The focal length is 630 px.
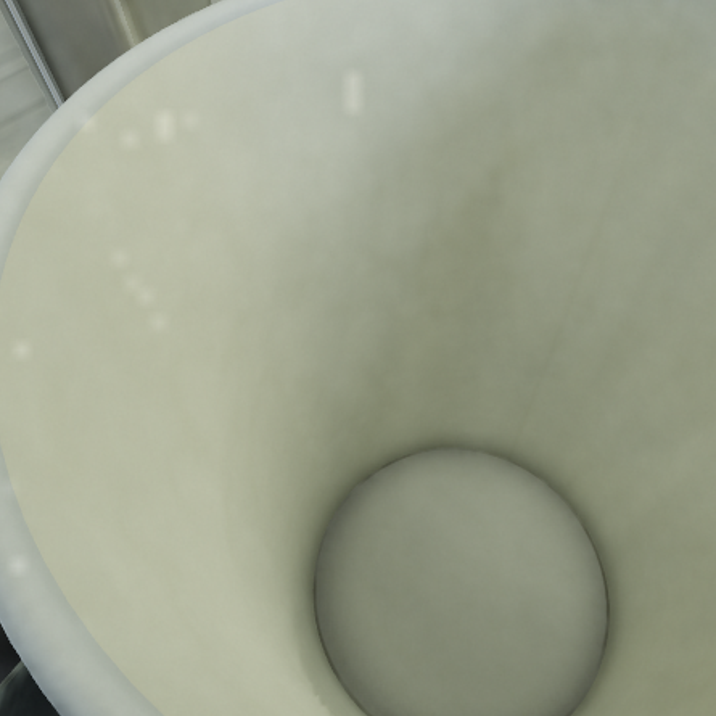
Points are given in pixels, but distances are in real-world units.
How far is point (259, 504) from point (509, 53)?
75mm

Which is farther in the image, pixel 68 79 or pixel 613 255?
pixel 68 79

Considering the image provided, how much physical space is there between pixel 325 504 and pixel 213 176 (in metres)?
0.081

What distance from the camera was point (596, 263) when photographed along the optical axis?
99mm

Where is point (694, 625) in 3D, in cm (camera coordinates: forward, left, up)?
(9.2, -4.9, -3.9)

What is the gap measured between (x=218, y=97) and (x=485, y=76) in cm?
3.6

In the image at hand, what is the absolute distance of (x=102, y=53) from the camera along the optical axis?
16.2 centimetres

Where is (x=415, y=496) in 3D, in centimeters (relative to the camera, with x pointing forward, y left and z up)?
(14.3, -1.3, -3.1)

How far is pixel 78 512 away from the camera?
0.044m

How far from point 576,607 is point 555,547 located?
0.012 meters

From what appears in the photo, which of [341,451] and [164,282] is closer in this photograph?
[164,282]

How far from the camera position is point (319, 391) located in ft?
0.375

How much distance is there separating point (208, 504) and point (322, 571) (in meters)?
0.062

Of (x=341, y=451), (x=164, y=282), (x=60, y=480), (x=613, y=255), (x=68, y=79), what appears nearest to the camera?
(x=60, y=480)

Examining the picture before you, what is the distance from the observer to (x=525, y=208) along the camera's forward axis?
0.317 ft

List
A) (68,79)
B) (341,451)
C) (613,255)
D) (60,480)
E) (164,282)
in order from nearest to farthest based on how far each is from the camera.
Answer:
(60,480) < (164,282) < (613,255) < (341,451) < (68,79)

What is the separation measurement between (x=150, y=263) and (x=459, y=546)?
0.095 meters

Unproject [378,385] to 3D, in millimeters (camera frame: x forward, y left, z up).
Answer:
(126, -4, -5)

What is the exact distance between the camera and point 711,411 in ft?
0.306

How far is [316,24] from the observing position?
0.072 metres

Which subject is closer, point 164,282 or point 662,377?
point 164,282

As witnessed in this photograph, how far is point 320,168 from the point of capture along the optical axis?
0.086 meters

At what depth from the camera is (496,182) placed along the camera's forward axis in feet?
0.309
